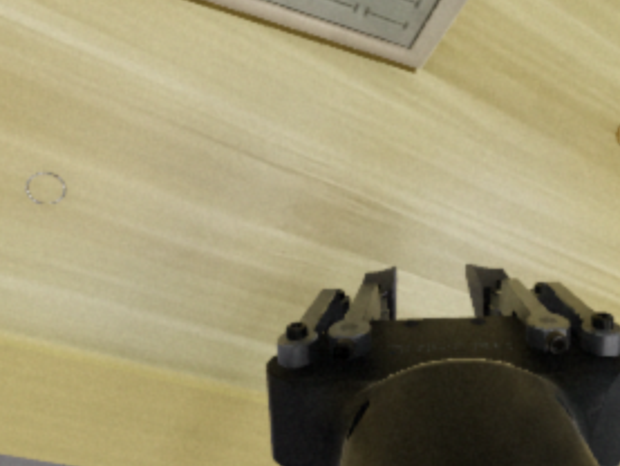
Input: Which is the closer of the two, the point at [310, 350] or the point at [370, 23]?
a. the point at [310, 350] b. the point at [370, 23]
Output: a.
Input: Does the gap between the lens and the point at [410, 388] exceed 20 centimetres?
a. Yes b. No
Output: b.
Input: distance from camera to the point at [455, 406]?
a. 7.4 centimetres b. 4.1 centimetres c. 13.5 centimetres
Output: a.
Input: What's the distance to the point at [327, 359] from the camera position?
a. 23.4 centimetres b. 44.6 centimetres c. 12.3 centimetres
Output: c.
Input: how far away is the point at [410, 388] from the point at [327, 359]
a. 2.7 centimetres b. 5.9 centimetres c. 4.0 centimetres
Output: c.
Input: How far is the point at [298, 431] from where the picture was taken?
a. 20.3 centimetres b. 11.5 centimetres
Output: b.
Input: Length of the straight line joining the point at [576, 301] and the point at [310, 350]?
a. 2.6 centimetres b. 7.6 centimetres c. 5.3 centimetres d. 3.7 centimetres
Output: b.
